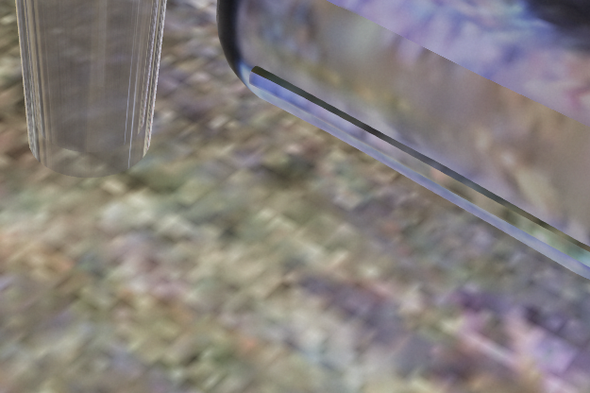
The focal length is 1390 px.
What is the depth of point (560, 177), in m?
0.26
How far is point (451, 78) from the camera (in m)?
0.27
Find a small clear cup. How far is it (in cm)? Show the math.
Position in the image: (95, 107)
Endpoints: (18, 31), (163, 31)
Span in the image = 163 - 18 = 145 px
Physical span ~ 2.9 cm
Distance from the camera = focal length * physical span / span in the image = 1390 * 2.9 / 145 = 27.8 cm
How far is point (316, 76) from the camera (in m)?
0.28
